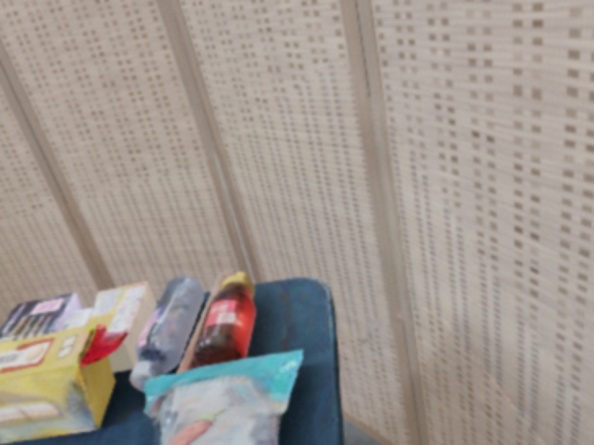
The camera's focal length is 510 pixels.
Prompt: Estimate how far from the lens the yellow snack package at (25, 390) is.
[A] 51 cm
[B] 35 cm
Response: [A] 51 cm

Prompt: How far off is the dark sauce bottle at (239, 317) from whoever took this picture?
[A] 103 cm
[B] 57 cm
[C] 32 cm
Response: [B] 57 cm

Prompt: Measure the yellow snack package at (25, 390) to the dark sauce bottle at (239, 317), straight line.
[A] 8 cm
[B] 23 cm
[C] 39 cm
[D] 13 cm
Response: [B] 23 cm

Prompt: If you stretched a string from the point at (385, 390) straight to the point at (372, 297), how long would it be?
[A] 27 cm
[B] 44 cm
Response: [A] 27 cm

Prompt: What's the length of the vector from the clear plastic bottle at (162, 348) to the point at (354, 136)?
[A] 75 cm
[B] 47 cm
[C] 30 cm
Response: [B] 47 cm

Prompt: is the camera less than 100 cm away from the clear plastic bottle at (162, 348)
[A] No
[B] Yes
Response: [B] Yes

Prompt: What's the range from the camera to the point at (139, 235)?
[A] 142 cm
[B] 68 cm
Response: [A] 142 cm

